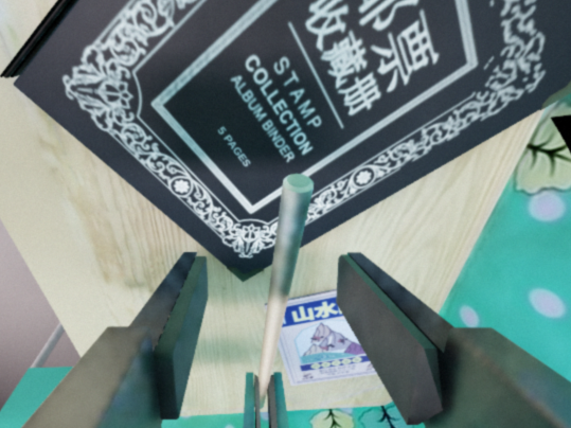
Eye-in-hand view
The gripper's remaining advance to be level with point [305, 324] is 254 mm.
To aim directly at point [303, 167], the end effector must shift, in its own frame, up.
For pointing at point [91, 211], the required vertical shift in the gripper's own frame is down.
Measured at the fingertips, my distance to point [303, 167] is 168 mm.
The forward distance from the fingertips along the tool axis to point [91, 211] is 206 mm.
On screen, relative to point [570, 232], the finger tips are lower.
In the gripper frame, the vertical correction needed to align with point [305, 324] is 197 mm down.
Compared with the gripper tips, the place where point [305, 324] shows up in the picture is lower.
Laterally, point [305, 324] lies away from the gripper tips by 75 mm to the right.
